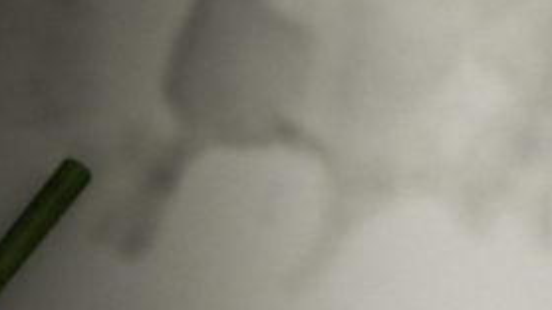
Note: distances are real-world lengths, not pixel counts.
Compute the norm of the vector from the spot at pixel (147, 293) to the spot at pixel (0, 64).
3.8 centimetres
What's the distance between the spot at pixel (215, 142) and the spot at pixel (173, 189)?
1.0 centimetres
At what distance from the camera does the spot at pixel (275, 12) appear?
17.7 centimetres
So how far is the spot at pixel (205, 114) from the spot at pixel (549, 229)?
5.1 centimetres
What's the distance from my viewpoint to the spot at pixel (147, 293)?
14.5 centimetres
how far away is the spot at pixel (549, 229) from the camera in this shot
16.8 centimetres
